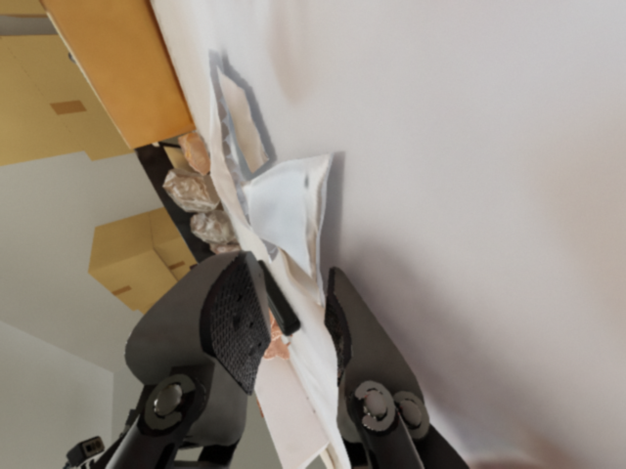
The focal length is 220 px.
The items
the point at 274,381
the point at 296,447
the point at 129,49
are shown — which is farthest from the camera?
the point at 274,381

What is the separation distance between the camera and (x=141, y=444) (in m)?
0.038

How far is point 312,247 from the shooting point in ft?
0.299

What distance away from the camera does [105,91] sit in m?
0.308

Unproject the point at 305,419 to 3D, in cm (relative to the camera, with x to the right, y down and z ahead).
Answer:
(-1.5, 38.9, 46.3)

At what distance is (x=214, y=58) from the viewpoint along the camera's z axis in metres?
0.121

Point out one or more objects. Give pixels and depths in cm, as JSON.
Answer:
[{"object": "crumpled white sheet", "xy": [295, 203], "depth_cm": 9.1}]

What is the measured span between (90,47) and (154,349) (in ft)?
1.398

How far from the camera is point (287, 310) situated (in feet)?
0.752

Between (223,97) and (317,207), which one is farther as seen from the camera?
(223,97)

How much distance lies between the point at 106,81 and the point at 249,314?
0.421m

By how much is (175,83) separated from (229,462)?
45.3 centimetres

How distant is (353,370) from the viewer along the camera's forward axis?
60 mm

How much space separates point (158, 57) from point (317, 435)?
0.713 m

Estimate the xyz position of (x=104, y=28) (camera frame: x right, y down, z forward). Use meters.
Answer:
(-0.262, -0.259, 0.277)

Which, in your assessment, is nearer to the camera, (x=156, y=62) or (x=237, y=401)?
(x=237, y=401)

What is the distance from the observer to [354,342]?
65 mm

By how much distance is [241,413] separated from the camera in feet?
0.227
